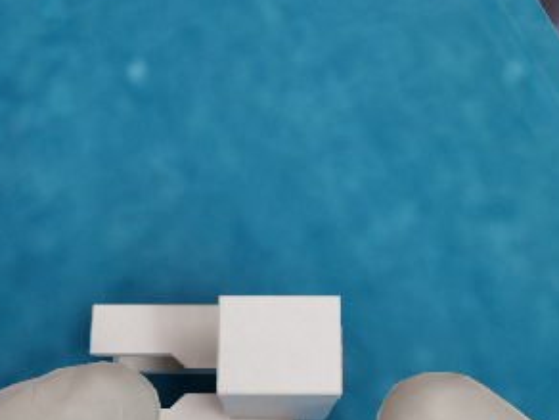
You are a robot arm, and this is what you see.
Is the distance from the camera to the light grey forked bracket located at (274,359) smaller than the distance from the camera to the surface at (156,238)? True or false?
true
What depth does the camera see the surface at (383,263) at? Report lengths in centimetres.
20.5
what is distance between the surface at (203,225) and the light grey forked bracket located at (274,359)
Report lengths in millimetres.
83
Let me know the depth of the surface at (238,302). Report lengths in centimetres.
13.0
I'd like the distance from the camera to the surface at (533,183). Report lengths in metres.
0.211
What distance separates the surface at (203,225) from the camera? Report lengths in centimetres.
20.7
